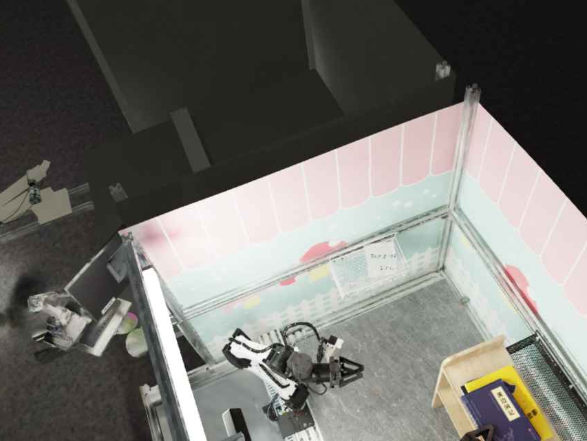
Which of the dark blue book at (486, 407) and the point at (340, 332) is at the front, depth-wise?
The dark blue book at (486, 407)
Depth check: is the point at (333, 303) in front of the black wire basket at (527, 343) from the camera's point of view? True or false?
False
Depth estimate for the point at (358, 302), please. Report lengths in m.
2.43 m
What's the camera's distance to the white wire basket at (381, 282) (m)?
2.00 m
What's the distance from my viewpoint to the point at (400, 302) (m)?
2.36 m
